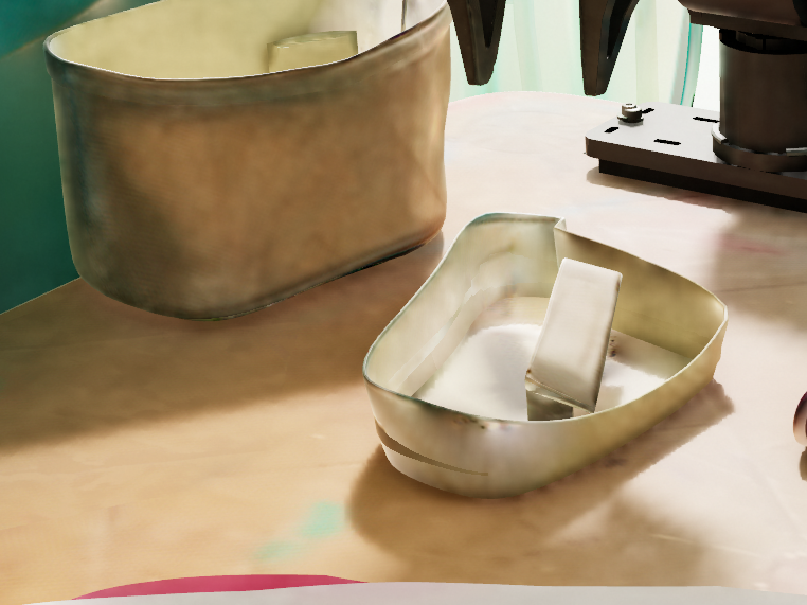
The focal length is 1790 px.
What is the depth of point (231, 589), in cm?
43.6
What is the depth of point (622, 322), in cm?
74.4
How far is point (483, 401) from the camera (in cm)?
69.4
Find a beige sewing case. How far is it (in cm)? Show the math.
Location: (270, 162)
Edges: (63, 201), (451, 77)
Apparent size = sqrt((451 - 63)^2 + (201 - 77)^2) = 407 px
Physical size: about 18.2 cm
Distance from the camera = focal length * physical size / apparent size = 1790 * 18.2 / 407 = 80.0 cm
